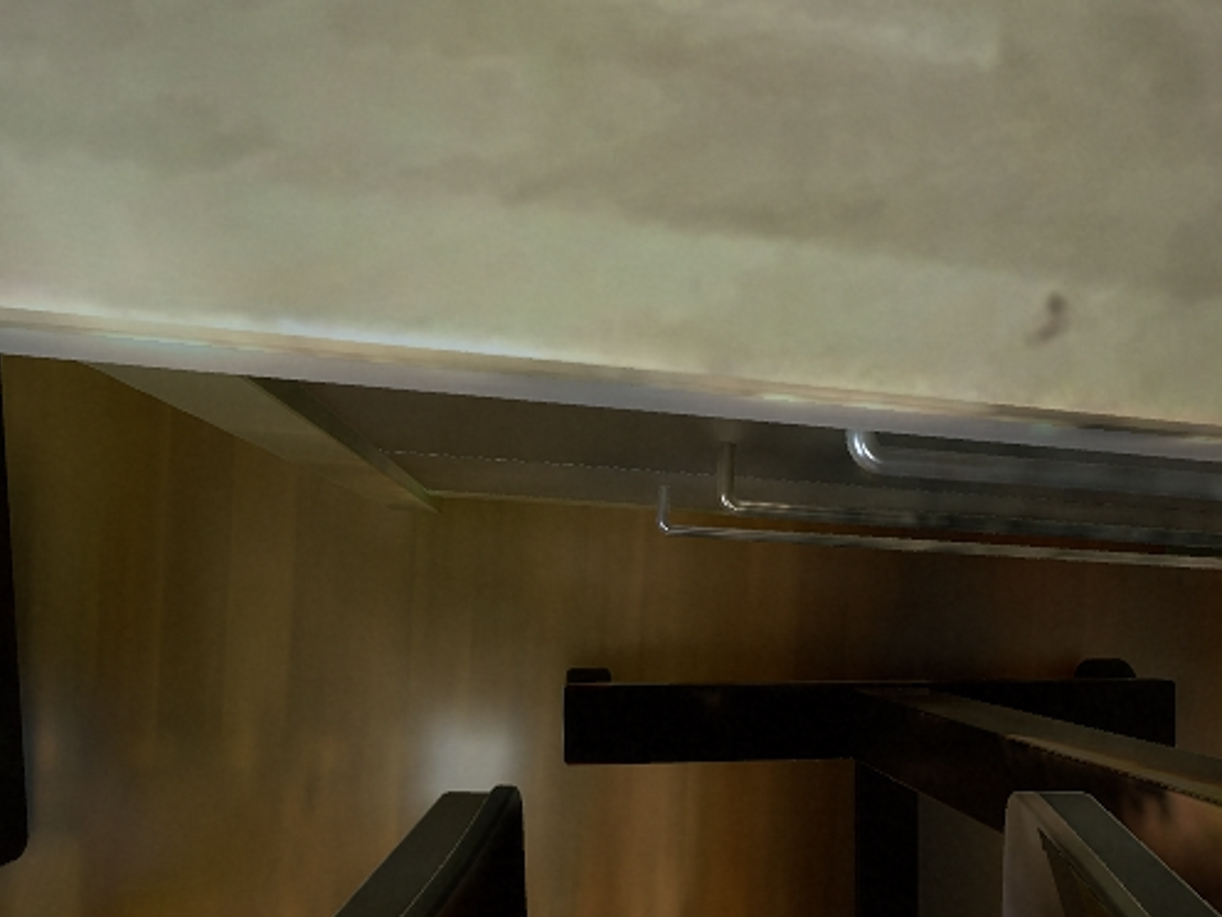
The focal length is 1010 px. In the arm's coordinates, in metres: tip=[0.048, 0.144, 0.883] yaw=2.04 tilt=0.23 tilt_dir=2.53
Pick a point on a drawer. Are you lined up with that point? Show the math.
Drawer: pixel (954, 464)
Where the gripper would land: (542, 605)
Error right in the picture: about 0.095 m
Error up in the picture: about 0.061 m
Picture right, in the arm's axes = (cos(yaw), sin(yaw)) = (cos(2.04), sin(2.04)) = (-0.452, 0.892)
Picture up, in the arm's axes = (-sin(yaw), cos(yaw)) = (-0.892, -0.452)
Move = error right * picture right + error up * picture up = 0.095 * (-0.452, 0.892) + 0.061 * (-0.892, -0.452) = (-0.097, 0.057) m
New position = tip + move = (0.048, 0.144) + (-0.097, 0.057) = (-0.049, 0.201) m
Length of the move = sqrt((-0.097)^2 + 0.057^2) = 0.113 m
Lined up (within 0.02 m)? 0.113 >= 0.02, so no
